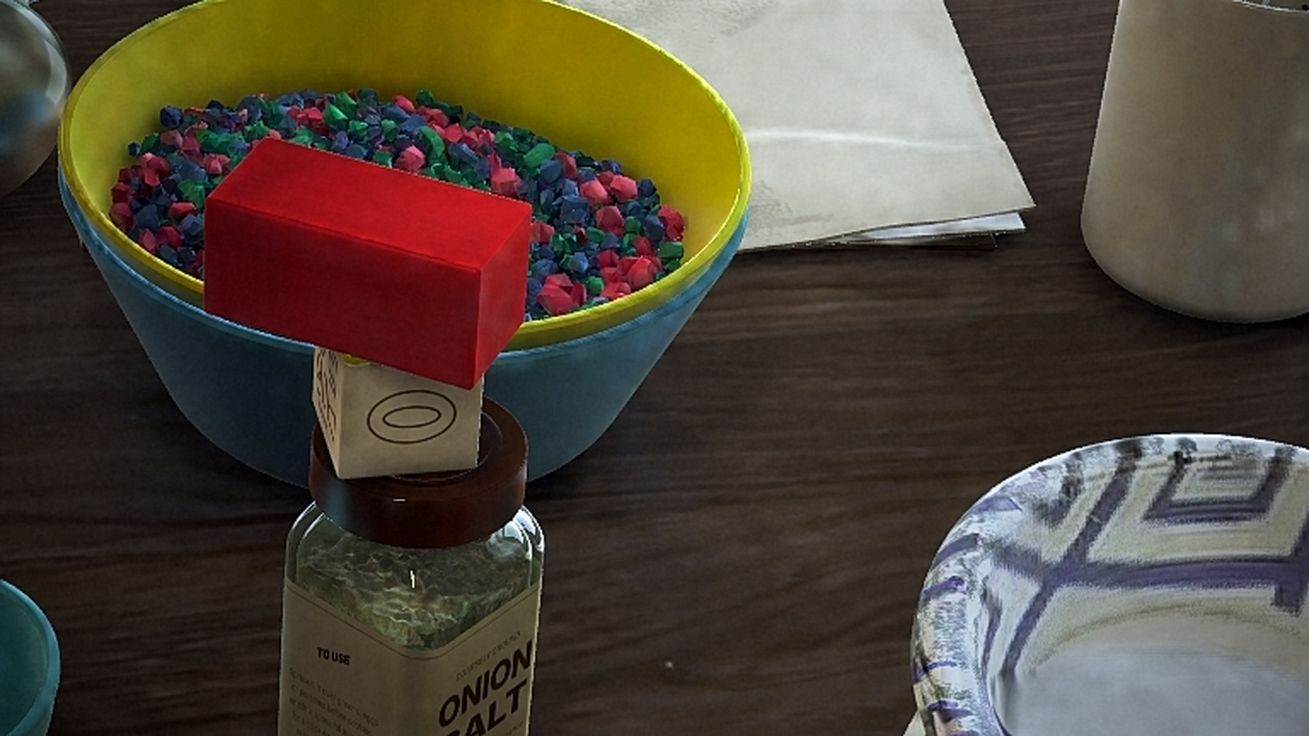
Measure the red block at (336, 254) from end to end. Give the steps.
True size ≈ 6.6 cm
Edges: (204, 221), (524, 303)
Apparent size = √((524 − 204)² + (303 − 221)²) = 330 px
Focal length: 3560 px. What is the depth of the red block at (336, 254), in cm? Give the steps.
Distance = focal length × true size / apparent size = 3560 × 6.6 / 330 = 71.2 cm
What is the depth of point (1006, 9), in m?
1.154
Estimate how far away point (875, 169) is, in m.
1.040
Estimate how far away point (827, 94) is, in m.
1.064
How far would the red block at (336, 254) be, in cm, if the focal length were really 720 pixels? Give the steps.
Distance = focal length × true size / apparent size = 720 × 6.6 / 330 = 14.4 cm
